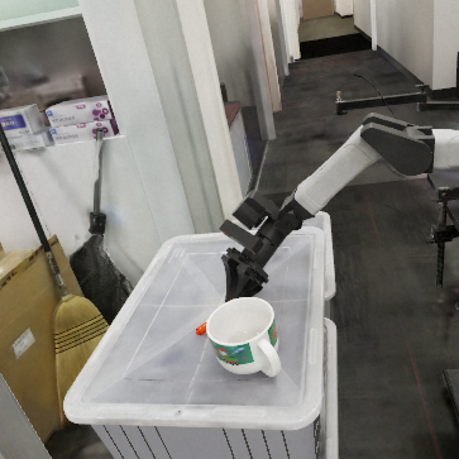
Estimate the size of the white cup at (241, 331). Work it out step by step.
Real size ≈ 13.4 cm
Opposite edges: (239, 298), (245, 374)
Apparent size = √((245 − 239)² + (374 − 298)²) = 76 px
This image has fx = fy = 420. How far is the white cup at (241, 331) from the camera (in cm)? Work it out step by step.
Distance = focal length × real size / apparent size = 420 × 13.4 / 76 = 74.1 cm
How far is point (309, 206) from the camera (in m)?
0.810
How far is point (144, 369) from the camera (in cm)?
77.9
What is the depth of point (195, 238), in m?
1.169
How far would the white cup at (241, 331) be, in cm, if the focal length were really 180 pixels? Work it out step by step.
Distance = focal length × real size / apparent size = 180 × 13.4 / 76 = 31.7 cm
